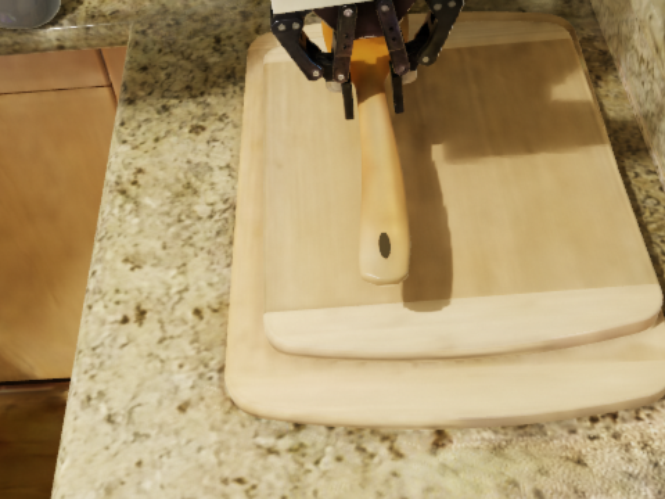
the larger wooden cutting board seen at (604, 370) depth (from camera) = 24in
the wooden spatula seen at (383, 197) observed depth = 24in
pixel (599, 149) camera range = 29in
pixel (125, 20) depth = 37in
